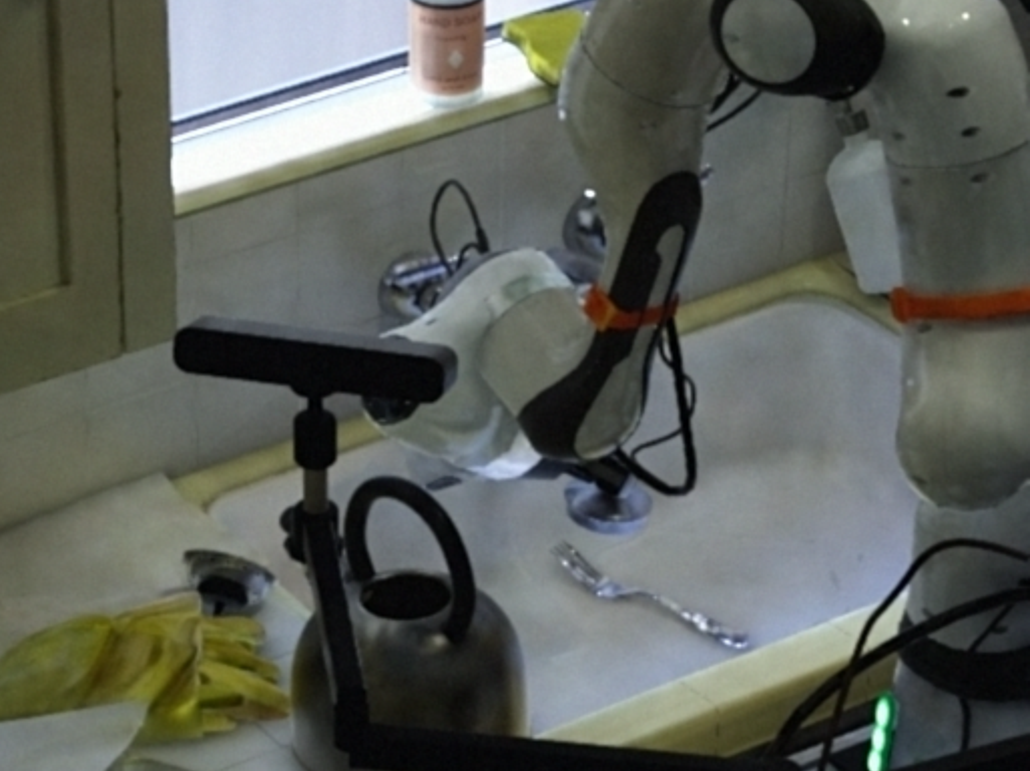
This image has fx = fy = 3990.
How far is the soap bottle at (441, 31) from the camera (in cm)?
346.5
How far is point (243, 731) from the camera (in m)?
3.199
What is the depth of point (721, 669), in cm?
324.5
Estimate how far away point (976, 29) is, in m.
2.720
